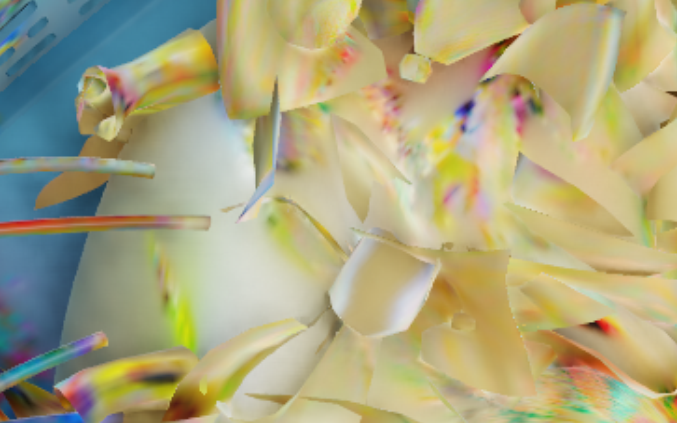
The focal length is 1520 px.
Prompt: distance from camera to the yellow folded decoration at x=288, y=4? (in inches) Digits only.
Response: 6.6

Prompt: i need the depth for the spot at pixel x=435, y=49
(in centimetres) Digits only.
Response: 16.6

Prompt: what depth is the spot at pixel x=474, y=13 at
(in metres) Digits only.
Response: 0.167

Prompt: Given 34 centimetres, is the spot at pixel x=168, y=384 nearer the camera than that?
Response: yes

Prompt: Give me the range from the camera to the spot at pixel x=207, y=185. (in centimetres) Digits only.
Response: 16.7

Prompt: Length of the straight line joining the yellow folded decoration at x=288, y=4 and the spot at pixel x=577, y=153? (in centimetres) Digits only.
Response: 3.5

